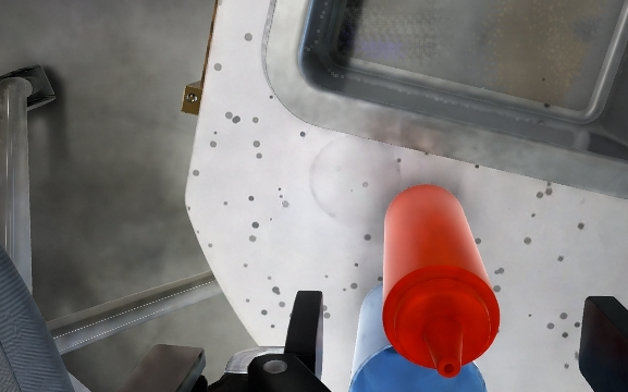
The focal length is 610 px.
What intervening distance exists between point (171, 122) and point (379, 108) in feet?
2.047

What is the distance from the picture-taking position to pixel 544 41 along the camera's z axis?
30.4 cm

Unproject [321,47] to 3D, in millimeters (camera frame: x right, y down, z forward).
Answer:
(4, -73, 296)

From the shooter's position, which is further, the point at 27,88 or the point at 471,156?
the point at 27,88

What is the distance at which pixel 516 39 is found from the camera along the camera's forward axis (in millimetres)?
305

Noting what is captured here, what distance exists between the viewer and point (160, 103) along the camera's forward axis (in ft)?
2.697

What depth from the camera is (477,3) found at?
0.989 feet

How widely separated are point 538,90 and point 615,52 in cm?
4.1

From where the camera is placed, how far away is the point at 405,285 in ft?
0.582

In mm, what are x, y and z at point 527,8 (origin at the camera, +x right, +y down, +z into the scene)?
(107, -94, 301)

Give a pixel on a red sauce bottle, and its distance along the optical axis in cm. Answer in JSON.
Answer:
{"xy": [436, 239], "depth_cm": 19.5}

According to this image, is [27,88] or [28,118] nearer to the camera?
[27,88]

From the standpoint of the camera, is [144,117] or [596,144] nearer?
[596,144]

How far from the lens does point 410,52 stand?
309mm

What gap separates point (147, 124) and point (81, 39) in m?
0.138

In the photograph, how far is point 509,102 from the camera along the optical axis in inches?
12.29

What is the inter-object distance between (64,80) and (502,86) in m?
0.677

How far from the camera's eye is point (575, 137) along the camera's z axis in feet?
0.890
